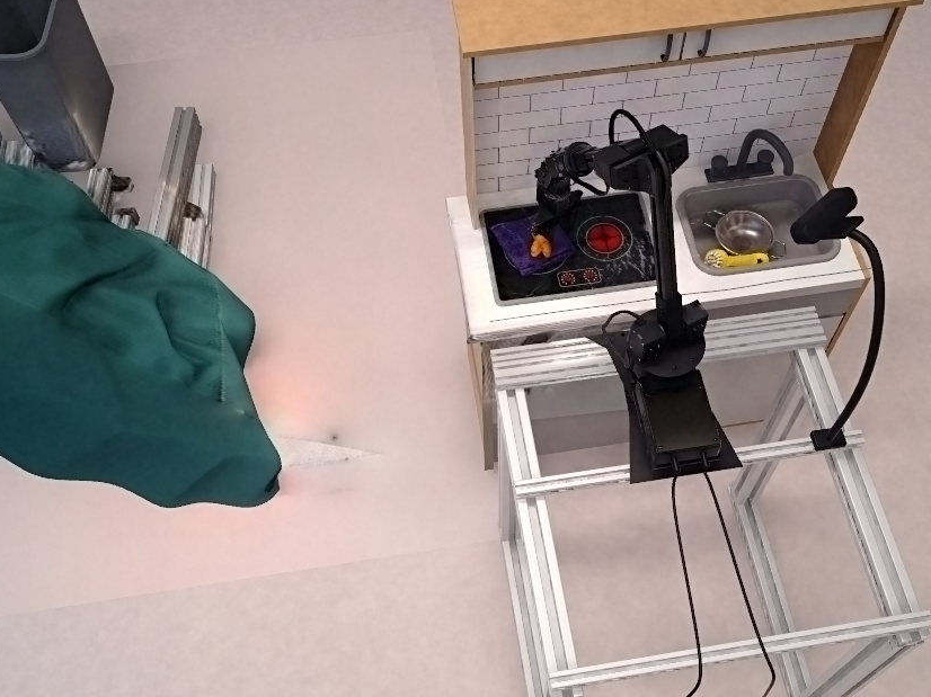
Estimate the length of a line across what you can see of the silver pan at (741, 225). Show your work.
Real size: about 7.7 cm
Edge pixels: (743, 255), (746, 210)
Size in pixels = sqrt((746 - 743)^2 + (255 - 210)^2) = 45 px
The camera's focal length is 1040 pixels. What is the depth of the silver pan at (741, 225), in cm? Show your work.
Distance = focal length * real size / size in pixels = 1040 * 7.7 / 45 = 178.0 cm
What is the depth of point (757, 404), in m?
2.01
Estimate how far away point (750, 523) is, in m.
1.98
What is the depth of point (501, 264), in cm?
167.4
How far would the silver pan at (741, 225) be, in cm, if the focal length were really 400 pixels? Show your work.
Distance = focal length * real size / size in pixels = 400 * 7.7 / 45 = 68.4 cm
